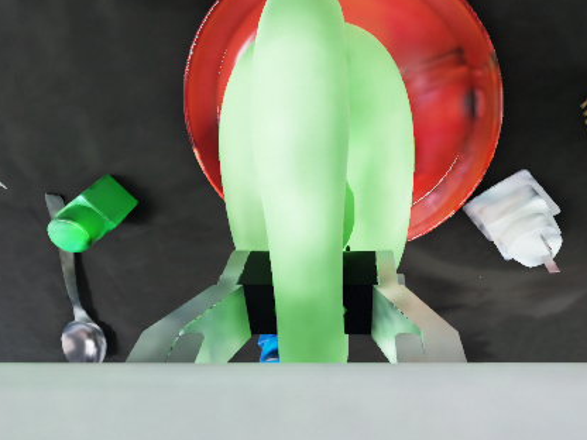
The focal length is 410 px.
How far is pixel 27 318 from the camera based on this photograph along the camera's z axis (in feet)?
1.414

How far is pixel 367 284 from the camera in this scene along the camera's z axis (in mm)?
101

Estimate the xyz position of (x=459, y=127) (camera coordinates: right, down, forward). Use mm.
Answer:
(114, -63, 259)

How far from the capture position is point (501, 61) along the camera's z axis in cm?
23.6

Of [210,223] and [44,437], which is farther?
[210,223]

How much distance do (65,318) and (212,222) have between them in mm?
194

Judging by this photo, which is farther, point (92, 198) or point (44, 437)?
point (92, 198)

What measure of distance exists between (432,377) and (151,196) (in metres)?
0.299

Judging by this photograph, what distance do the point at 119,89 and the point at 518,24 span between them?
0.259 metres

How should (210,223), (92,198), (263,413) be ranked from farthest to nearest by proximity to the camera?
1. (210,223)
2. (92,198)
3. (263,413)

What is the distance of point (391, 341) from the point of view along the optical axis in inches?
3.89

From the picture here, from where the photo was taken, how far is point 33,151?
0.327 metres

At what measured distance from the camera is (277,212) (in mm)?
85

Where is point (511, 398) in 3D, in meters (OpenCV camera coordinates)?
(0.035, 0.028, 0.061)

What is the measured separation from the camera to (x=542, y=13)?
0.714 ft

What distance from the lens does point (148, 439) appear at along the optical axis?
0.064 metres

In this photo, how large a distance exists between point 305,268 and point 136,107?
0.812 ft
